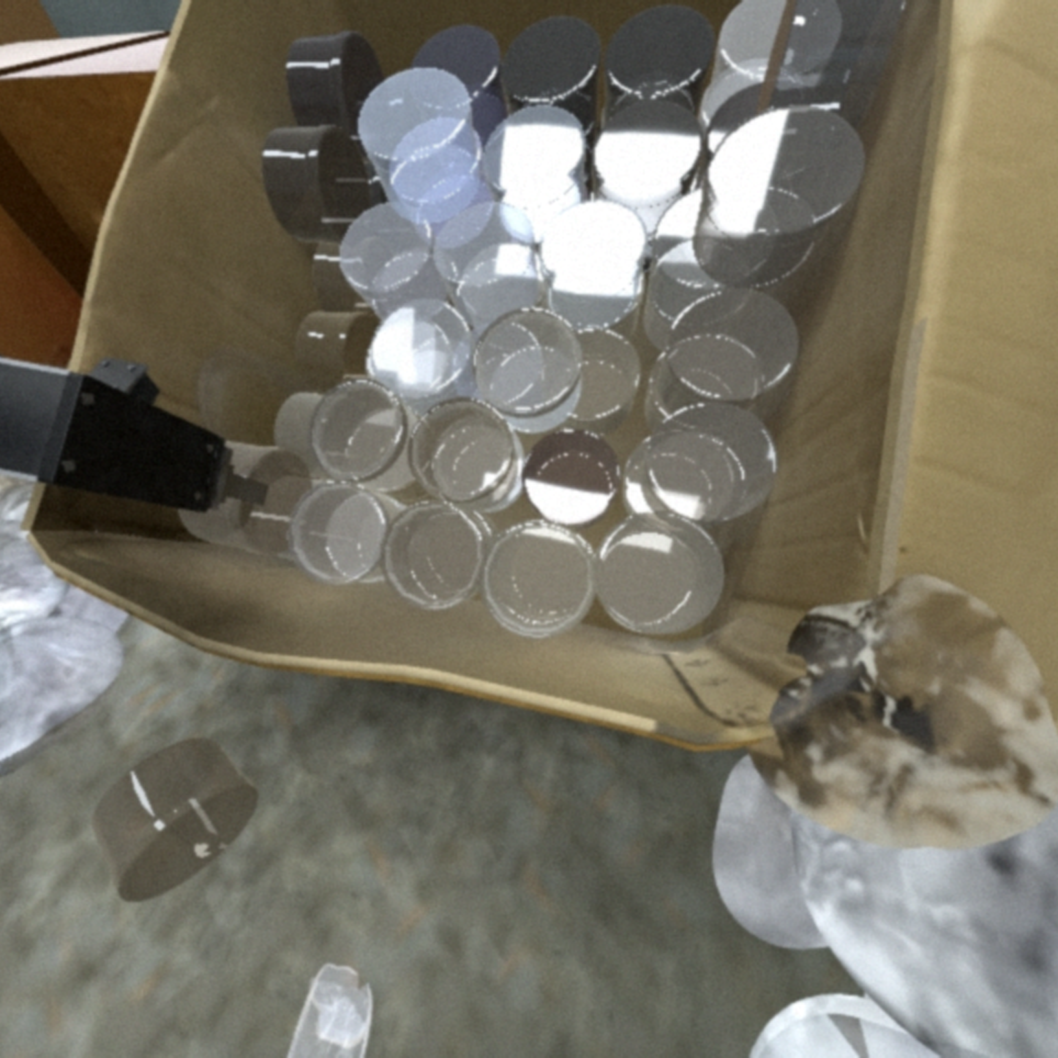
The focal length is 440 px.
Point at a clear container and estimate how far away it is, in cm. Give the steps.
Position in the image: (772, 168)
Edge pixels: (712, 152), (826, 233)
Size in pixels = sqrt((826 - 712)^2 + (233 - 152)^2) = 140 px
True size: about 9.5 cm
Depth = focal length * true size / size in pixels = 440 * 9.5 / 140 = 29.9 cm
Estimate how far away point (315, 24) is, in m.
0.451
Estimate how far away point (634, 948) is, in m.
0.319
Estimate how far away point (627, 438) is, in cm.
48.0
